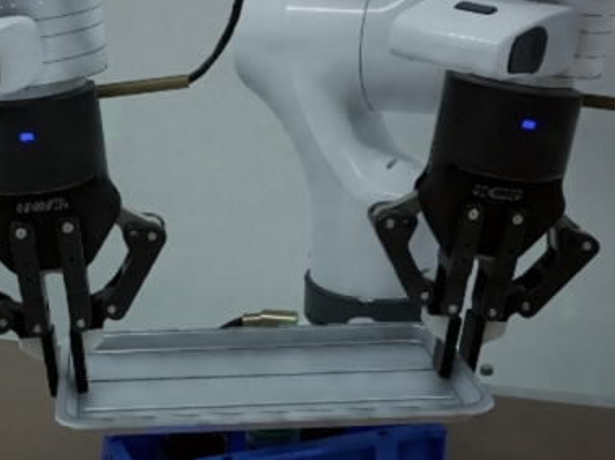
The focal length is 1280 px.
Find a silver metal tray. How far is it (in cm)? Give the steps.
Location: (303, 379)
Opposite edges: (57, 385), (471, 369)
Size in pixels = √((471 - 57)² + (385 - 369)²) = 414 px
True size ≈ 23.6 cm
Distance = focal length · true size / size in pixels = 1280 · 23.6 / 414 = 73.0 cm
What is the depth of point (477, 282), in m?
0.745
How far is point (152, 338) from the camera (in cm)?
79.6
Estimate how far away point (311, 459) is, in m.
0.708
